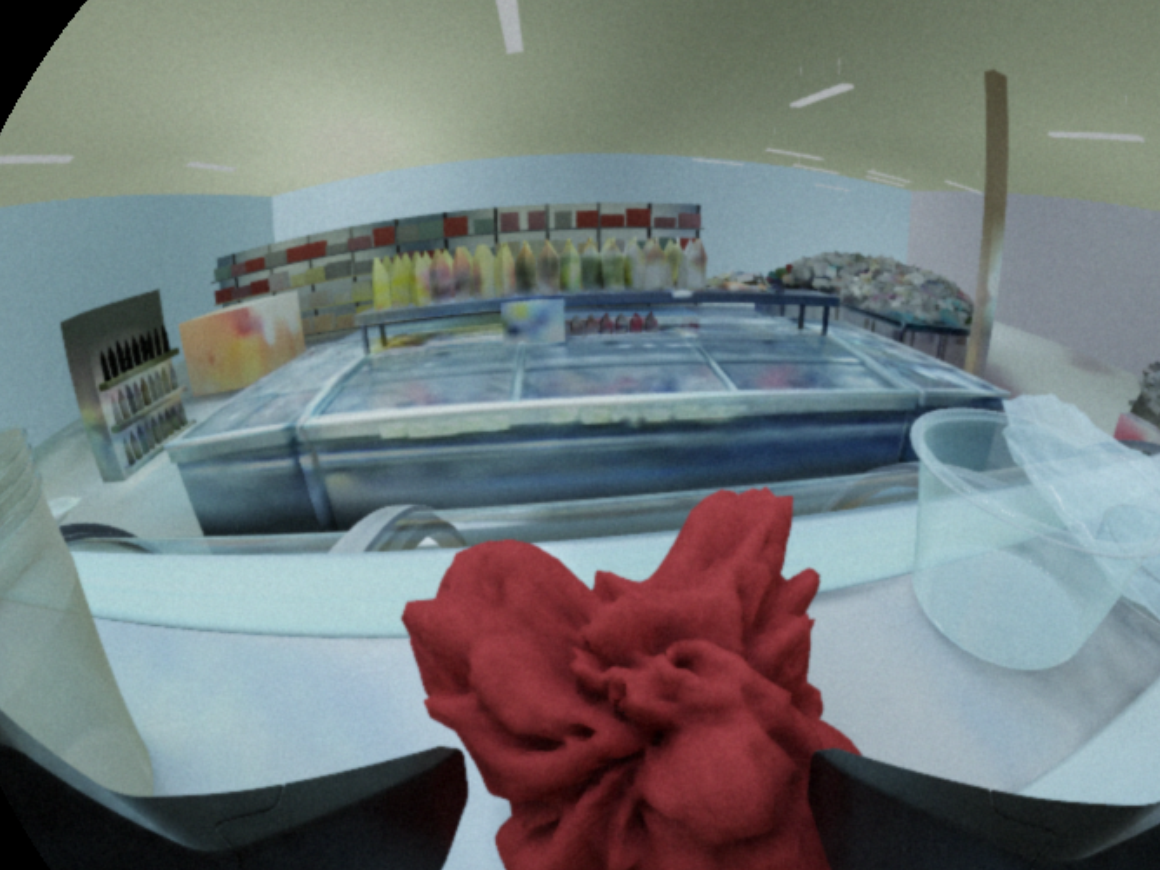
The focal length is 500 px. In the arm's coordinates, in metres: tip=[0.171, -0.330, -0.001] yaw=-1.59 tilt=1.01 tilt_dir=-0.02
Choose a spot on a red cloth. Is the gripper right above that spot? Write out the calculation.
Red cloth: pixel (663, 702)
Going straight down, the gripper lands at: (637, 825)
Gap right in the picture ~ 0.005 m
Gap up in the picture ~ 0.016 m
Picture right, in the arm's axes = (cos(yaw), sin(yaw)) = (cos(-1.59), sin(-1.59)) = (-0.019, -1.000)
Picture up, in the arm's axes = (-sin(yaw), cos(yaw)) = (1.000, -0.019)
Move = gap right * picture right + gap up * picture up = 0.005 * (-0.019, -1.000) + 0.016 * (1.000, -0.019) = (0.016, -0.005) m
Goal = tip + move = (0.171, -0.330) + (0.016, -0.005) = (0.187, -0.335) m
Length of the move = sqrt(0.016**2 + (-0.005)**2) = 0.017 m
Lined up (within 0.02 m)? 0.017 < 0.02, so yes
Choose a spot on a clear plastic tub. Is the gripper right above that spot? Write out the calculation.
Clear plastic tub: pixel (1014, 528)
Going straight down, the gripper lands at: (637, 825)
Gap right in the picture ~ 0.134 m
Gap up in the picture ~ 0.081 m
Picture right, in the arm's axes = (cos(yaw), sin(yaw)) = (cos(-1.59), sin(-1.59)) = (-0.019, -1.000)
Picture up, in the arm's axes = (-sin(yaw), cos(yaw)) = (1.000, -0.019)
Move = gap right * picture right + gap up * picture up = 0.134 * (-0.019, -1.000) + 0.081 * (1.000, -0.019) = (0.078, -0.136) m
Goal = tip + move = (0.171, -0.330) + (0.078, -0.136) = (0.249, -0.466) m
Length of the move = sqrt(0.078**2 + (-0.136)**2) = 0.157 m
Lined up (within 0.02 m)? 0.157 >= 0.02, so no
